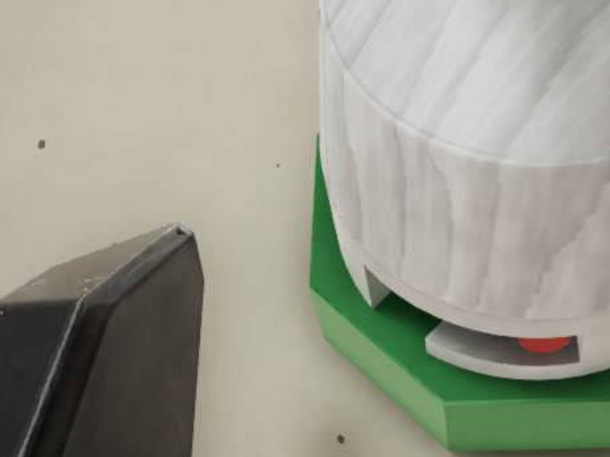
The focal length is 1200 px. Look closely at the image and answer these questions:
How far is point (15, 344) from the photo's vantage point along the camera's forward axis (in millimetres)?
78

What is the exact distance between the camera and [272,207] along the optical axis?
0.459 feet

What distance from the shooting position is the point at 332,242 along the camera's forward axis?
0.121 m

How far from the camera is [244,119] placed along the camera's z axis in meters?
0.147

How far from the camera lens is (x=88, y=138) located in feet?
0.489

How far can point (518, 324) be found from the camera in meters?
0.100

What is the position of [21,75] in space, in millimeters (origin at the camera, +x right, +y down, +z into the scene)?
(-35, -19, 156)

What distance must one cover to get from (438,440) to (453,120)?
0.045 m

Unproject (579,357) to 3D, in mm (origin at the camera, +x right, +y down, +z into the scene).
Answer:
(25, 12, 107)

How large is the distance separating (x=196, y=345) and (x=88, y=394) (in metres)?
0.031

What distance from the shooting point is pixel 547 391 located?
0.109 meters

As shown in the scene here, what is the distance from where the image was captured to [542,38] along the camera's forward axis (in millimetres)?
83
